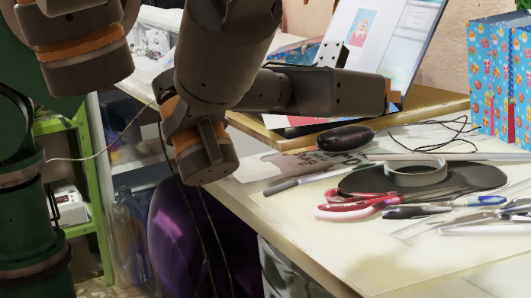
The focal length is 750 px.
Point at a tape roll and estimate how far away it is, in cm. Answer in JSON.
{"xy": [439, 165], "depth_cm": 109.9}
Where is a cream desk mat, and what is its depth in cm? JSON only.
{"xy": [356, 251], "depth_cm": 89.5}
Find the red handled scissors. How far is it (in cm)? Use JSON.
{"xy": [328, 211], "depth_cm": 98.7}
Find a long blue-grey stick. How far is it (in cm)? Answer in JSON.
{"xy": [329, 174], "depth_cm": 112.7}
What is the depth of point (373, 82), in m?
0.748
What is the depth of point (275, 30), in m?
0.462
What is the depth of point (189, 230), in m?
2.028
